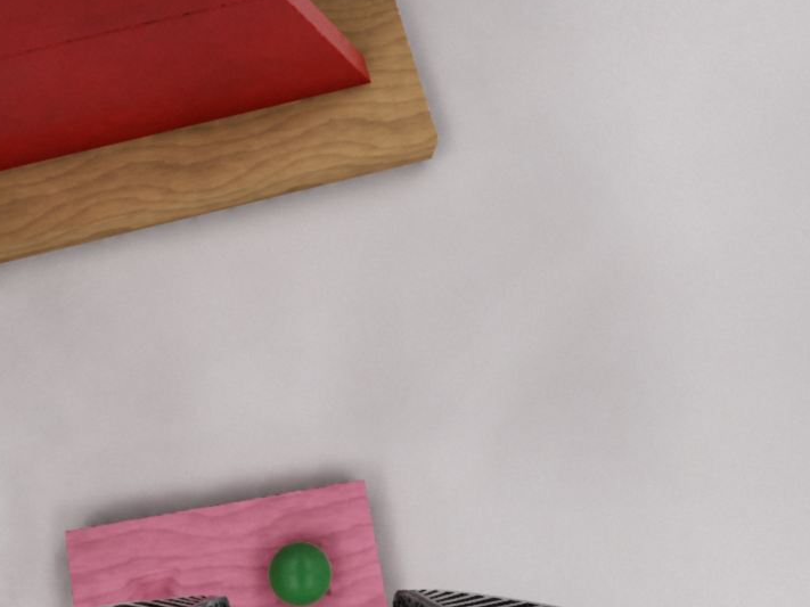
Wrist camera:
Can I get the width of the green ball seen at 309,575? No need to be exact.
2cm.

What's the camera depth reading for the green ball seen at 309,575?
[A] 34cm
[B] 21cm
[B] 21cm

